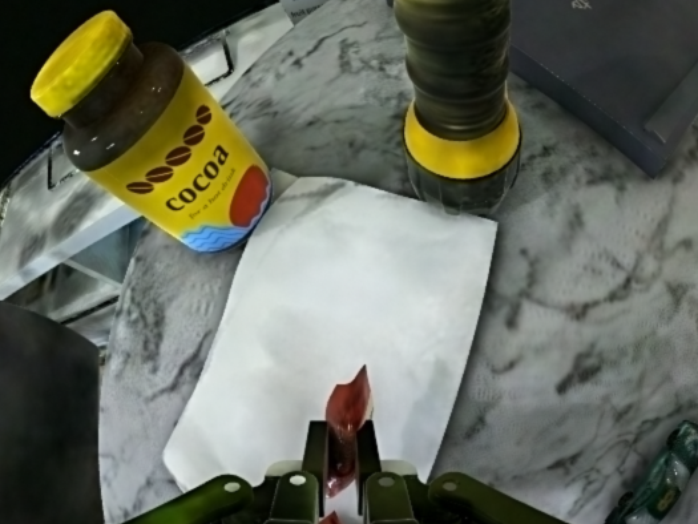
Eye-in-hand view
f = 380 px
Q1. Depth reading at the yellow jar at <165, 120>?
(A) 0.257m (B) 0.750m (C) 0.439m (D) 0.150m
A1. (D) 0.150m

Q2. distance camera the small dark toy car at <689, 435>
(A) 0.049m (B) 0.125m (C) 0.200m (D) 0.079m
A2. (B) 0.125m

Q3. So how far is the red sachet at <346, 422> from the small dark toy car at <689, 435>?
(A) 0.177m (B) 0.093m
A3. (A) 0.177m

